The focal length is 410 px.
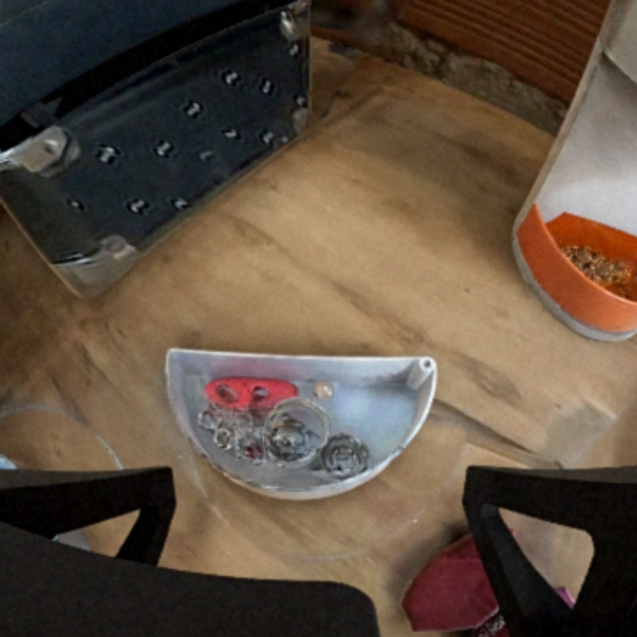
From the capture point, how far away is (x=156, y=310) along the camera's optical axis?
180mm

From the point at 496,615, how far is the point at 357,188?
217 mm

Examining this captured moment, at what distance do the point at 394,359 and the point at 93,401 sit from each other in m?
0.128

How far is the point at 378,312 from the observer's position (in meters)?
0.183

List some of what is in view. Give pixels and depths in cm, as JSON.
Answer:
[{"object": "black jewellery case", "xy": [135, 35], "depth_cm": 12.8}, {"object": "orange half round tray", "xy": [532, 228], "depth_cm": 17.7}, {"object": "white half round tray", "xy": [399, 405], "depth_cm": 16.0}, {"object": "wide silver ring", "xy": [317, 441], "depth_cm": 15.2}, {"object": "red hair clip", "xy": [244, 396], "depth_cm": 15.6}]

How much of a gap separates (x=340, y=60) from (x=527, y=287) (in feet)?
0.815

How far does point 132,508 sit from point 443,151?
0.252m

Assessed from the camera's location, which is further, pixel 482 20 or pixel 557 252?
pixel 482 20

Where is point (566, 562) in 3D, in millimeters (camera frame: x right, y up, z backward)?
(101, -105, -127)

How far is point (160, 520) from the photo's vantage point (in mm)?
98

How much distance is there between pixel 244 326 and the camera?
17.8 cm

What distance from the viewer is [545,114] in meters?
0.259

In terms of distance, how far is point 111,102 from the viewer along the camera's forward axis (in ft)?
0.389

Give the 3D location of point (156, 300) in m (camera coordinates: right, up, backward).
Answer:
(-0.077, 0.007, -0.183)

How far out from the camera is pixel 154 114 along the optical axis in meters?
0.139

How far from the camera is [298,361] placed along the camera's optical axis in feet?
0.482

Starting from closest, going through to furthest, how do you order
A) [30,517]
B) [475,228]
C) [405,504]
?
1. [30,517]
2. [405,504]
3. [475,228]

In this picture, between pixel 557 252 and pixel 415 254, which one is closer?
pixel 557 252
